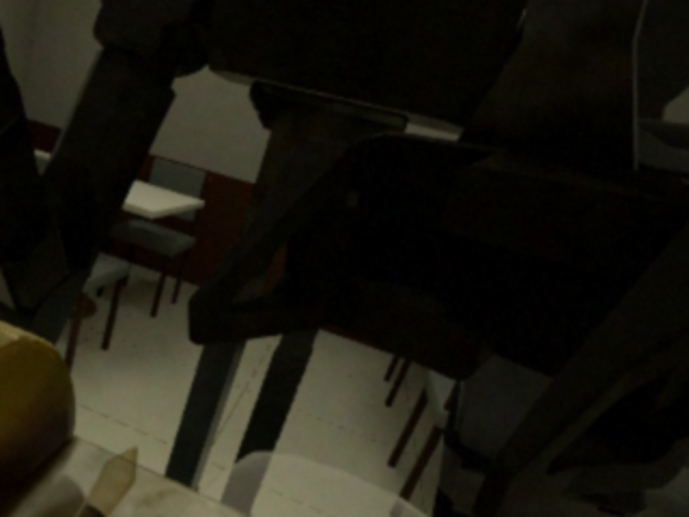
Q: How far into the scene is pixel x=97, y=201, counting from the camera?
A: 537 millimetres
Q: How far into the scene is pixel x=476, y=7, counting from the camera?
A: 535 millimetres
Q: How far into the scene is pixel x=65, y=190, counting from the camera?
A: 540 millimetres
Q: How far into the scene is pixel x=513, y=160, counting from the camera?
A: 179 millimetres
